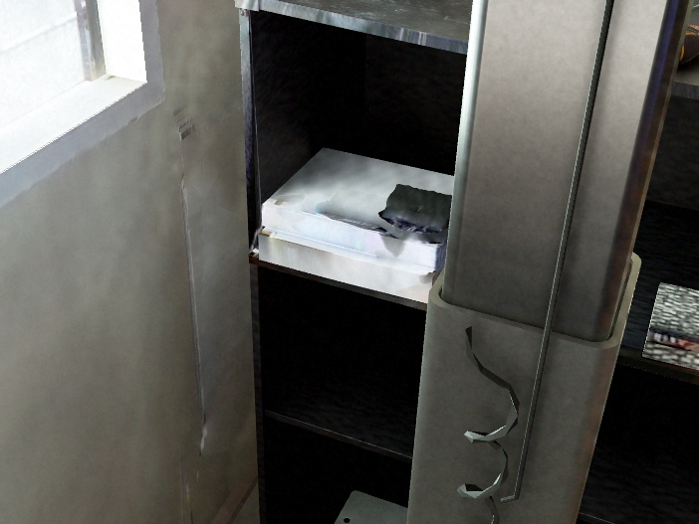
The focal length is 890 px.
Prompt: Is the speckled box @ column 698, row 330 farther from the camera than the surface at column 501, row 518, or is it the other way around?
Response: the speckled box @ column 698, row 330

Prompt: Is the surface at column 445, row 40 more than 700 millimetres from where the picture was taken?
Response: yep

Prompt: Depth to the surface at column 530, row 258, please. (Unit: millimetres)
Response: approx. 649 millimetres

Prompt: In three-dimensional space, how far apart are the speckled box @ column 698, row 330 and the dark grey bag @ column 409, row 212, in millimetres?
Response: approx. 421 millimetres

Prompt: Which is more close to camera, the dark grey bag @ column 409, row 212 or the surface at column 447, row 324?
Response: the surface at column 447, row 324

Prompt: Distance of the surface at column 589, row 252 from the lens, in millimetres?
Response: approx. 627 millimetres

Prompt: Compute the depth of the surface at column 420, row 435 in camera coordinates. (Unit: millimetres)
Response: approx. 776 millimetres

